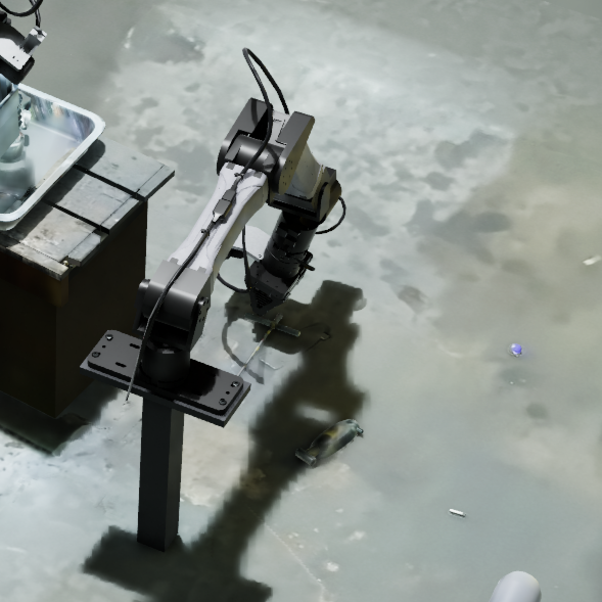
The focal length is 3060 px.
Estimate depth: the point at x=282, y=405. Measure in m.
4.39
i need the depth for the silver tray seen at x=43, y=139
Measure in m.
4.31
The point at x=297, y=550 or the point at x=164, y=33, which one's closer?
point at x=297, y=550
